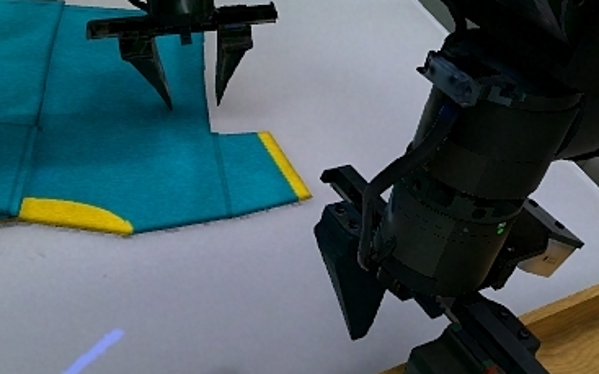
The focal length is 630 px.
The surface at (508, 22) from the surface at (150, 90), distance?
A: 469 millimetres
B: 2795 millimetres
C: 851 millimetres
D: 1542 millimetres
Answer: A: 469 millimetres
How much greater is the camera distance to the surface at (345, 40) than to the surface at (501, 126)?
A: 581 millimetres
B: 342 millimetres
Answer: A: 581 millimetres
between the surface at (150, 90) and the surface at (376, 371) which is further from camera
A: the surface at (150, 90)
B: the surface at (376, 371)
Answer: A: the surface at (150, 90)
Who is nearer to the camera, the surface at (226, 271) or the surface at (446, 203)?
A: the surface at (446, 203)
B: the surface at (226, 271)
Answer: A: the surface at (446, 203)
Roughly how far is the surface at (345, 40) from the surface at (376, 371) in the actual scene?
A: 508 millimetres
B: 249 millimetres
Answer: A: 508 millimetres
Give the depth of the surface at (508, 22) relative to the camera.
A: 526 millimetres
B: 243 millimetres
C: 1139 millimetres
D: 112 millimetres
Answer: B: 243 millimetres
